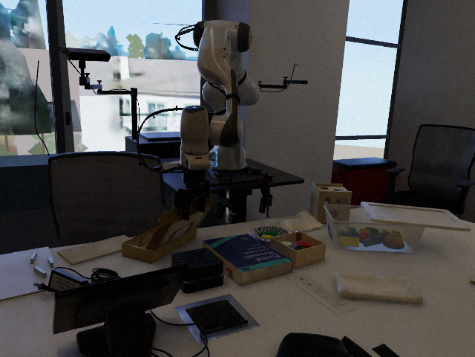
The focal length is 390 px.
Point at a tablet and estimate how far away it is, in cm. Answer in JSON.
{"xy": [107, 338], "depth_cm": 80.0}
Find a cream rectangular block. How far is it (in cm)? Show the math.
Location: (371, 290)
Opposite edges: (336, 284), (417, 291)
Size in the image = sqrt((417 - 336)^2 + (291 - 284)^2) = 81 px
Actual size ≈ 22.4 cm
Depth = focal length * actual size / size in the image = 390 * 22.4 / 81 = 107.9 cm
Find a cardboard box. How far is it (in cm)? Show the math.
Location: (165, 235)
Opposite edges: (126, 257), (211, 207)
Size in the image = sqrt((211 - 126)^2 + (257 - 207)^2) = 99 px
Actual size ≈ 33.5 cm
Depth = focal length * actual size / size in the image = 390 * 33.5 / 99 = 132.0 cm
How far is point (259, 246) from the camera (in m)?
1.297
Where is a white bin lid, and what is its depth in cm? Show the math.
Location: (427, 213)
Opposite edges: (364, 211), (462, 221)
Size in the image = sqrt((462 - 364)^2 + (221 - 211)^2) = 99 px
Actual size ≈ 34.3 cm
Depth = focal length * actual size / size in the image = 390 * 34.3 / 99 = 135.1 cm
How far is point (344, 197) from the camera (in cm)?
164.4
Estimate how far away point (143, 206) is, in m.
1.666
